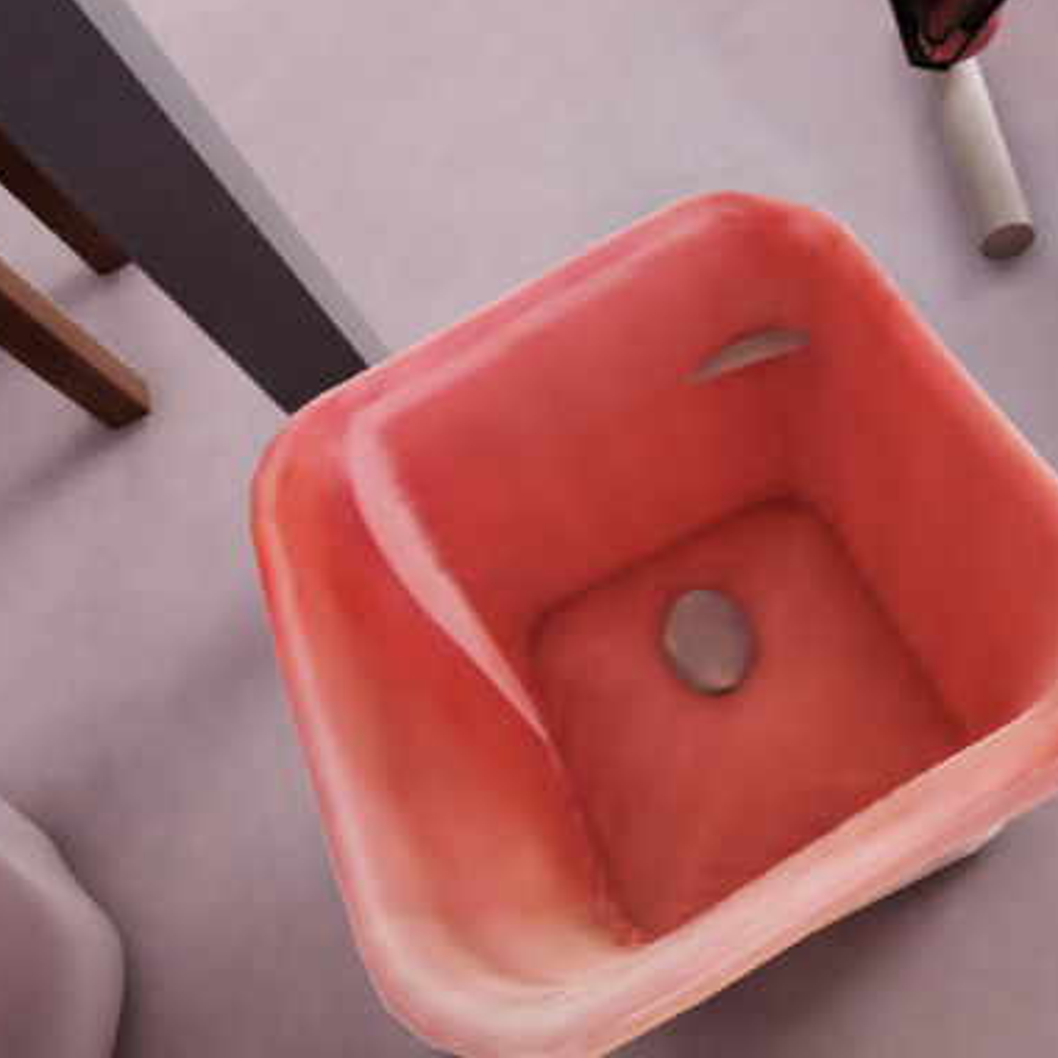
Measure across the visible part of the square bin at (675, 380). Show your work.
Real size ≈ 19.4 cm
Edges: (317, 804), (1010, 421)
Size in pixels = √((1010 − 317)² + (804 − 421)²) = 792 px
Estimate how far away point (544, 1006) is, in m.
0.198
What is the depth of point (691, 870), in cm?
36.1
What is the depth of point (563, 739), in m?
0.396
